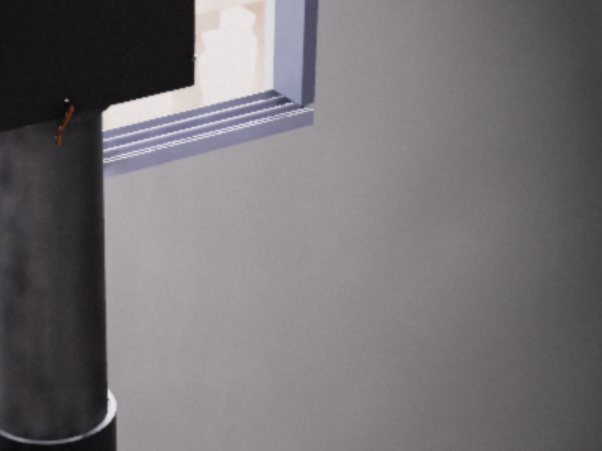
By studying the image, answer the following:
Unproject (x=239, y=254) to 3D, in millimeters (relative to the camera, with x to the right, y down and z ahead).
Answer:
(-95, 45, 2922)

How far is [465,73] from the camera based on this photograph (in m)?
3.06

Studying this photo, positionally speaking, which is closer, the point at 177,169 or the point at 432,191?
the point at 177,169

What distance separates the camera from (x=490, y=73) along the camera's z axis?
121.69 inches

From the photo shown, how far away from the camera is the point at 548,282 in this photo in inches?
133.41

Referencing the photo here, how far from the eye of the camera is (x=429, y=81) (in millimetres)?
3016

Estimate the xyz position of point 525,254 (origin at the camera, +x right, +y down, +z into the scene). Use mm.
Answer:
(394, 51, 3319)

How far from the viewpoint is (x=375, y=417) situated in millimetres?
3257

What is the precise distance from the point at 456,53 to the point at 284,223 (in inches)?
15.51

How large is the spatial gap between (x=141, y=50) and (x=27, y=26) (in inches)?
5.68

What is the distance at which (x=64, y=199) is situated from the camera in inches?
80.61

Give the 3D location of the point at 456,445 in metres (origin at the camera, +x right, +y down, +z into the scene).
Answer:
(0.282, 0.400, 3.417)

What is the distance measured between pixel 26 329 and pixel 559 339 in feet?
5.15

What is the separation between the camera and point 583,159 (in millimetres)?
3310

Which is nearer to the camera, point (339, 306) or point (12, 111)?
point (12, 111)

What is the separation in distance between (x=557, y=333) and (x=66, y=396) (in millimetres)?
1498

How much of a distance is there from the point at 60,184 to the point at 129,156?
0.69 m

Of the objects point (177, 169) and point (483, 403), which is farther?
point (483, 403)

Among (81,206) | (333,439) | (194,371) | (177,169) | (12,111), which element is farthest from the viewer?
(333,439)

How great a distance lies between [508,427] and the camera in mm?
3485

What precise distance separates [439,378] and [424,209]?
35.4 centimetres

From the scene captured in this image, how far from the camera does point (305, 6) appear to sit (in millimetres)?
2804

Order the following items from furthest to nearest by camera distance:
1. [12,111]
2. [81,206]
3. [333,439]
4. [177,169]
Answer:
[333,439], [177,169], [81,206], [12,111]
